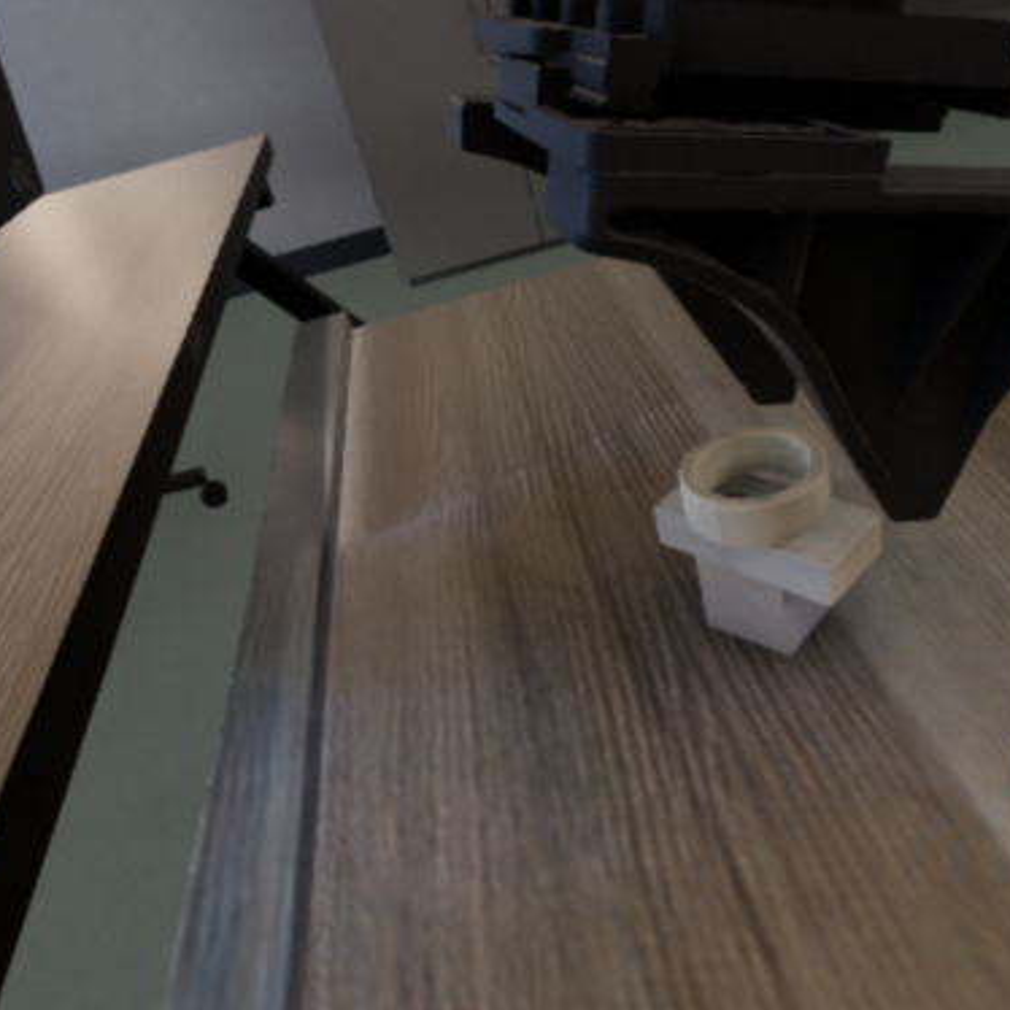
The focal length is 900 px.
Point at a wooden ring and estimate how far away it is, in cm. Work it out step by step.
Location: (741, 517)
Opposite edges: (681, 487), (828, 487)
Size in the image = 828 - 681 = 147 px
True size: about 4.0 cm
Distance = focal length * true size / size in the image = 900 * 4.0 / 147 = 24.5 cm
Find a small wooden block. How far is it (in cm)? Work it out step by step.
Location: (760, 611)
Opposite edges: (702, 590), (809, 631)
Size in the image = sqrt((809 - 702)^2 + (631 - 590)^2) = 115 px
True size: about 3.5 cm
Distance = focal length * true size / size in the image = 900 * 3.5 / 115 = 27.4 cm
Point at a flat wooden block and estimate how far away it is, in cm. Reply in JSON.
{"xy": [814, 576], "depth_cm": 24.7}
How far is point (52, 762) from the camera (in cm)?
13.5
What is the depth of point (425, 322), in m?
0.58
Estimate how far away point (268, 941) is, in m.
0.23
